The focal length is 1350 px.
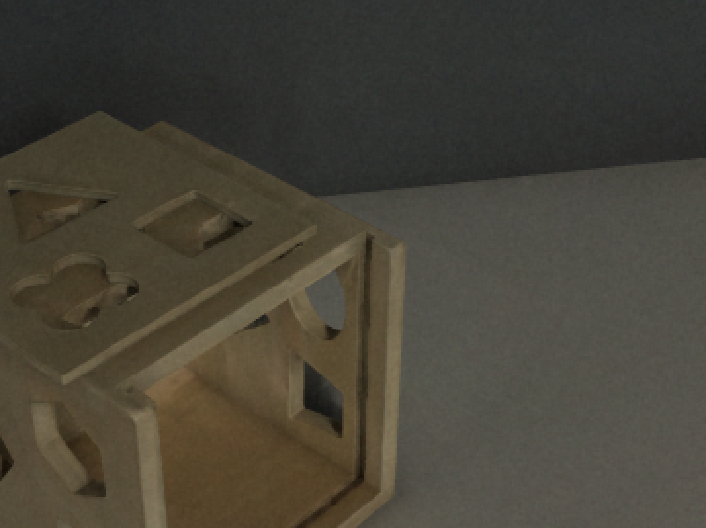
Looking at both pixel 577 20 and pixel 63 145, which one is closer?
pixel 63 145

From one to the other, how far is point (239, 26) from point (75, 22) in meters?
0.089

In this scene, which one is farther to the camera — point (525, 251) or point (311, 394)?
point (525, 251)

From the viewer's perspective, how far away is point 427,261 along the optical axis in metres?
0.762

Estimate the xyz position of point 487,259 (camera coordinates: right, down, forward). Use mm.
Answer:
(76, -3, 764)

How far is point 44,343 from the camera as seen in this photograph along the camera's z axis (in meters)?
0.468

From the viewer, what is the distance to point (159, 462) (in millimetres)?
464

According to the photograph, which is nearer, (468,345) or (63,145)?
(63,145)

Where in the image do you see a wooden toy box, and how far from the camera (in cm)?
[81,485], 50.5 cm

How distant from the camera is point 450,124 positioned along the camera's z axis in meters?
0.804

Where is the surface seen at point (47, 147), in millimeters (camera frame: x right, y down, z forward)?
(-130, -50, 576)

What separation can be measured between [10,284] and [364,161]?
1.134 ft

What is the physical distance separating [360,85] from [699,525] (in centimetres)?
31.7

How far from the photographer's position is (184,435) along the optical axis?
0.629m

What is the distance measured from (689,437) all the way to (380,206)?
0.804 feet

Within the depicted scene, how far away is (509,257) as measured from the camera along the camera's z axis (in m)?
0.766

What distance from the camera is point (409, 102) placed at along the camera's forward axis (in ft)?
2.592

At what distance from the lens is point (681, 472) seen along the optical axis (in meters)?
0.627
